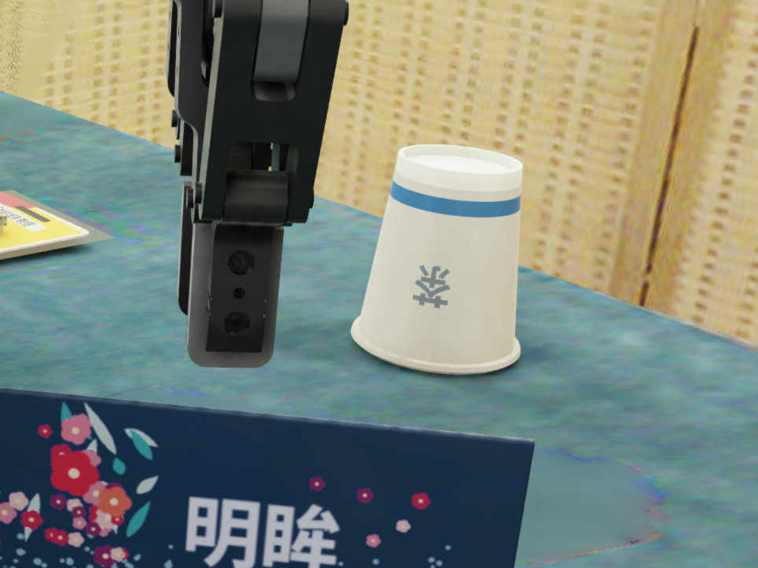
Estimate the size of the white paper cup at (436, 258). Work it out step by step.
True span: about 10.2 cm
Edge pixels: (435, 373), (438, 144)
Span in the image = sqrt((438 - 435)^2 + (373 - 144)^2) = 229 px
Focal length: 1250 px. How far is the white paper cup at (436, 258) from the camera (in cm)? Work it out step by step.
Distance from the camera = focal length * true span / span in the image = 1250 * 10.2 / 229 = 55.7 cm
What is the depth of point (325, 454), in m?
0.271
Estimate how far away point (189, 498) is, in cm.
27.6
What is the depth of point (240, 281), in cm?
30.3
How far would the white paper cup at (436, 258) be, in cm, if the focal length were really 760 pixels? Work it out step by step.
Distance from the camera = focal length * true span / span in the image = 760 * 10.2 / 229 = 33.9 cm
